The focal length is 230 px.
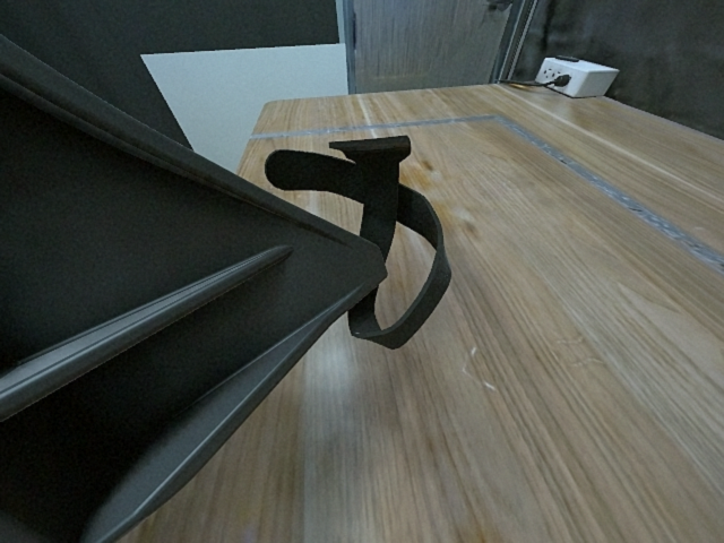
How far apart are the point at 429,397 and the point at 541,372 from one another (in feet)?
0.250

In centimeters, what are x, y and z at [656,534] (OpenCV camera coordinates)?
(13.4, 12.0, 10.6)

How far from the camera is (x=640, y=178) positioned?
29.2 cm

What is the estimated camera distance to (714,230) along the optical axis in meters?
0.230

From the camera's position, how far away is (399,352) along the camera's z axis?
0.163m

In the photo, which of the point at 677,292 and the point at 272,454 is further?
the point at 677,292

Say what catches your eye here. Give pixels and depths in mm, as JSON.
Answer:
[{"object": "white box", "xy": [562, 76], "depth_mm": 492}]

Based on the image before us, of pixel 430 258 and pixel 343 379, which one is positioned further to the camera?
pixel 430 258

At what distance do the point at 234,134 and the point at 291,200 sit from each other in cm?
169.8

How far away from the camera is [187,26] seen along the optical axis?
1185 millimetres

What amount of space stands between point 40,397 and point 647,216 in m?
0.410

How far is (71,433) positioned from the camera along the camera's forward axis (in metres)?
0.036

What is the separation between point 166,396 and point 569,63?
812 millimetres

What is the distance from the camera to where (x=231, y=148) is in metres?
1.618

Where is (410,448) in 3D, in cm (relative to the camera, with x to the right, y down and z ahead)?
(2.7, 9.8, 12.9)

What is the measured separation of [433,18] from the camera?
133.6 cm

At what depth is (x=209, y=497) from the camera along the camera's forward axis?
0.119 meters

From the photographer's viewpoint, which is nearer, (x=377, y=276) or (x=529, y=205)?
(x=377, y=276)
